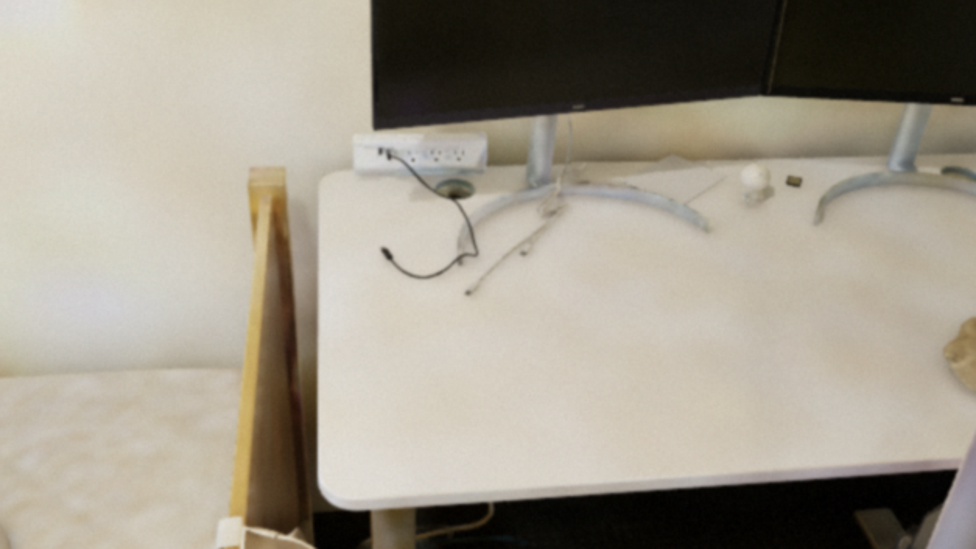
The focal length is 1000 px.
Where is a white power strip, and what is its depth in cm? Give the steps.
Pixel: (453, 160)
Opposite edges: (353, 155), (487, 154)
Size in pixels = √((487 − 353)² + (155 − 154)²) = 134 px
Actual size ≈ 22.1 cm
Depth = focal length × actual size / size in pixels = 1000 × 22.1 / 134 = 164.9 cm
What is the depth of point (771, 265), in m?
1.494
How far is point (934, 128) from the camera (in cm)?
183.4
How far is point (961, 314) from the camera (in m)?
1.408
